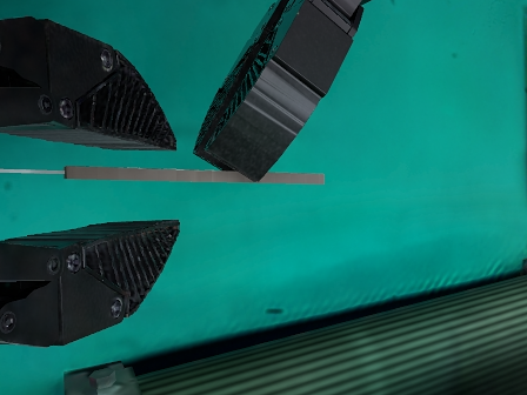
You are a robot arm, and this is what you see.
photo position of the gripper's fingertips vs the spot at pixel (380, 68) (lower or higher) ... Lower.
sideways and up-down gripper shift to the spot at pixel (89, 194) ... Left by 4.3 inches, down by 0.2 inches.
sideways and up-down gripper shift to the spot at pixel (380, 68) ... Right by 3.4 inches, up by 4.1 inches.
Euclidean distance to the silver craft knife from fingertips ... 0.6 inches.
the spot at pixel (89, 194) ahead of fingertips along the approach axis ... 5.3 inches.
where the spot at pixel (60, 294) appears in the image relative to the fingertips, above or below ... Below.
